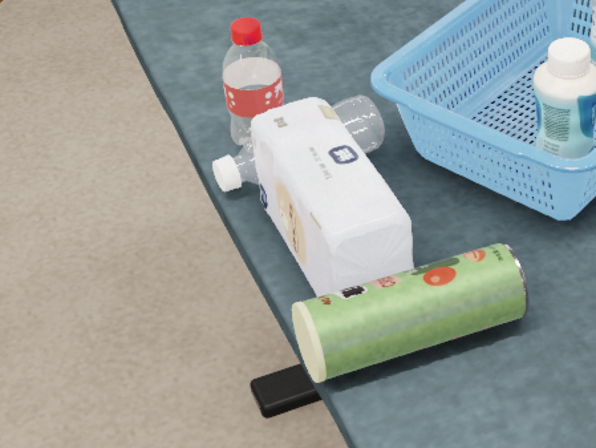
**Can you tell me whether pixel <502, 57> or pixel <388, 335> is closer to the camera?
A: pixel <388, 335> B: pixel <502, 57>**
A

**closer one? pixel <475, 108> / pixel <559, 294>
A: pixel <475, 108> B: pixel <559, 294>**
B

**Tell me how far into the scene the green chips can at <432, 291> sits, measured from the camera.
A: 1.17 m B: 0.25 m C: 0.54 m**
A

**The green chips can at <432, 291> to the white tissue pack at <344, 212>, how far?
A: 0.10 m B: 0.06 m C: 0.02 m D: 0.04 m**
A

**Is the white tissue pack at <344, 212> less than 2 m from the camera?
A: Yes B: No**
A

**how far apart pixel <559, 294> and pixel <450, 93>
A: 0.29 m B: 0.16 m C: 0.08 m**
A

